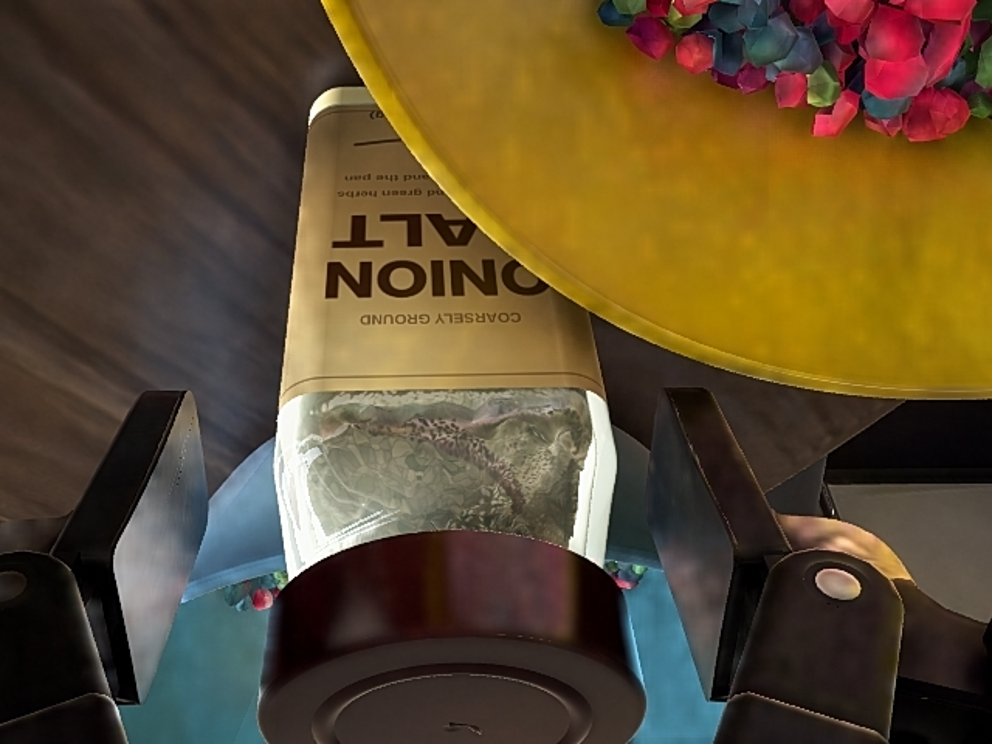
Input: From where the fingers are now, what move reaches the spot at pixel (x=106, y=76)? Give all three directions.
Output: Head 5.5 centimetres to the left, 4.1 centimetres up and 5.0 centimetres forward.
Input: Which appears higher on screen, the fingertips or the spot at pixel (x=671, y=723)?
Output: The fingertips are higher in the camera image.
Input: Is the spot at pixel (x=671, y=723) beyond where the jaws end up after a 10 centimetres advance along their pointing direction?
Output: no
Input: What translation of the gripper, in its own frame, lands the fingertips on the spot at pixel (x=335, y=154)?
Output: Estimate: 1.4 centimetres to the left, 3.3 centimetres up and 3.0 centimetres forward.
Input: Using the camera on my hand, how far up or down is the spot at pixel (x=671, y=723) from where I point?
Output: Jog 13.5 centimetres down.
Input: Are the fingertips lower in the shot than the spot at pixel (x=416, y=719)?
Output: No.
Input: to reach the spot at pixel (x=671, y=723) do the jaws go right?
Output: yes
